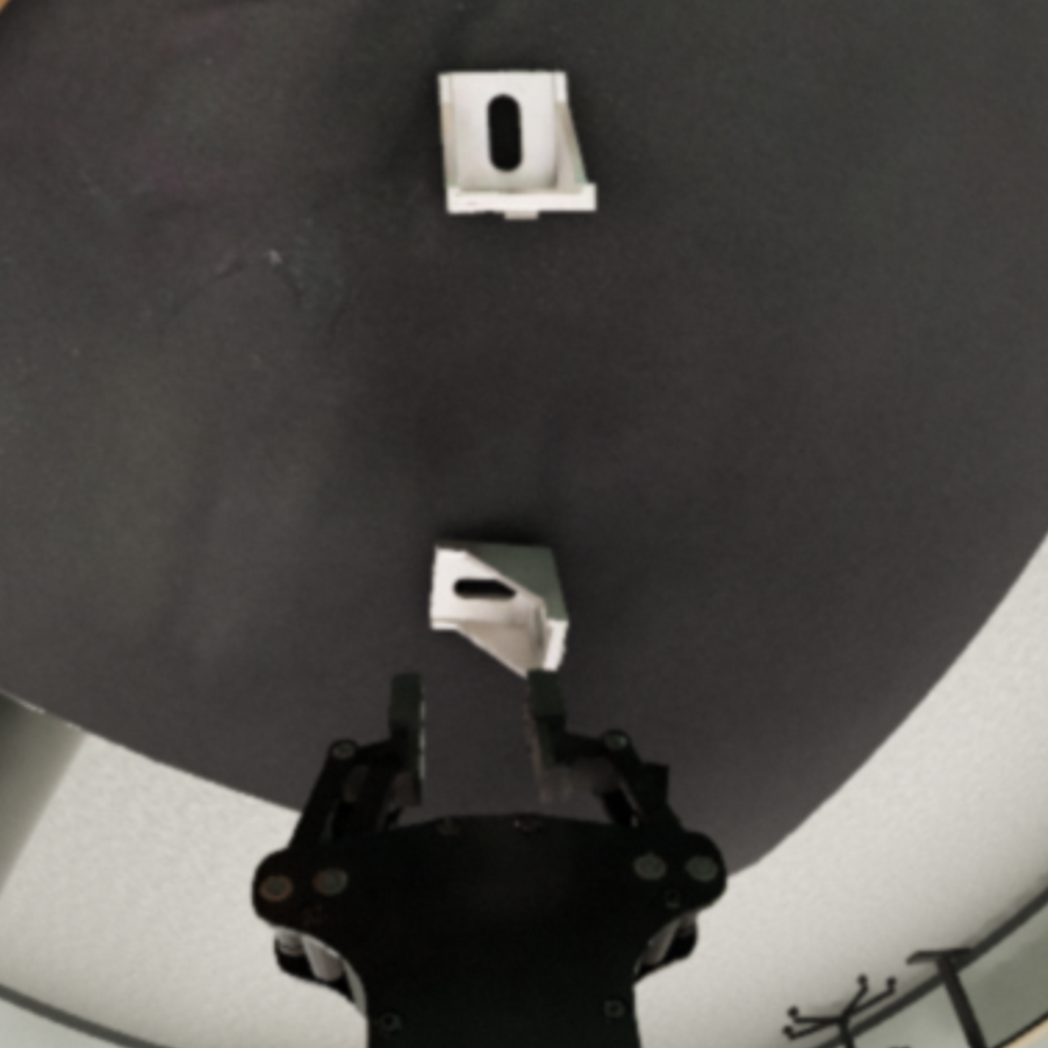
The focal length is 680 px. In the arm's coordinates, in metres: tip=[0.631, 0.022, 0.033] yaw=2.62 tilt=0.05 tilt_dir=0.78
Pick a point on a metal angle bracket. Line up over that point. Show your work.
Metal angle bracket: pixel (533, 622)
Spot straight below the gripper: (466, 575)
Gap right in the image ≈ 0.022 m
Gap up in the image ≈ -0.015 m
Image right, in the arm's axes = (cos(yaw), sin(yaw)) = (cos(2.62), sin(2.62)) = (-0.867, 0.498)
Image up, in the arm's axes = (-sin(yaw), cos(yaw)) = (-0.498, -0.867)
Move = gap right × image right + gap up × image up = 0.022 × (-0.867, 0.498) + (-0.015) × (-0.498, -0.867) = (-0.012, 0.024) m
Target = tip + move = (0.631, 0.022) + (-0.012, 0.024) = (0.619, 0.046) m
Length of the move = √((-0.012)² + 0.024²) = 0.027 m
Lined up before the move (within 0.02 m)? 0.027 ≥ 0.02, so no
